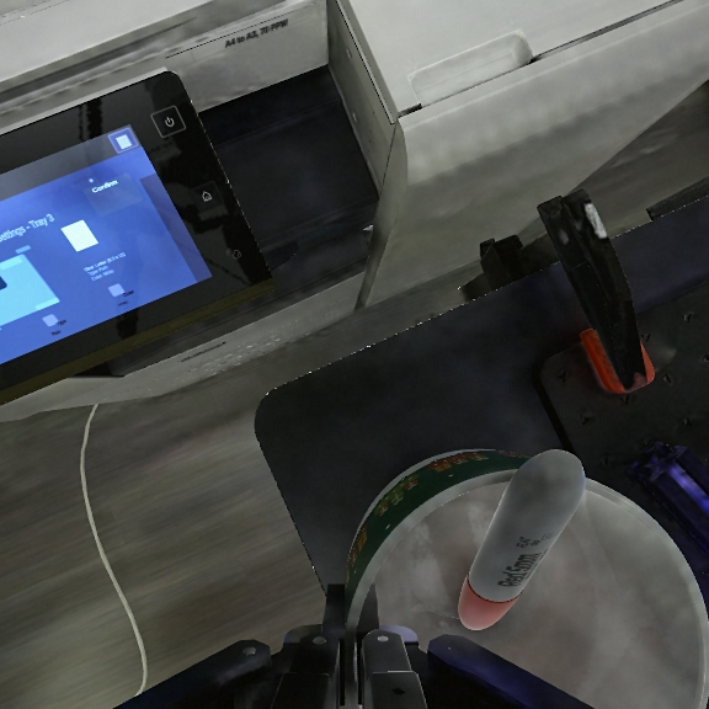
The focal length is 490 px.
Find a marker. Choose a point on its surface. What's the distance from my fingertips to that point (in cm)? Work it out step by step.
Where the fingertips would meet: at (351, 613), depth ≈ 18.6 cm
Marker: at (558, 476), depth ≈ 13.3 cm
Ahead = object depth − fingertip depth = 13.3 − 18.6 = -5.3 cm
Right of the fingertips ≈ 5.6 cm
Down from the fingertips ≈ -6.4 cm
Total distance = √(ahead² + right² + down²) = √((-5.3)² + 5.6² + (-6.4)²) = 10.0 cm
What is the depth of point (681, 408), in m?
0.267
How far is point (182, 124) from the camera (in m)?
0.354
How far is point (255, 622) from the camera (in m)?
1.343
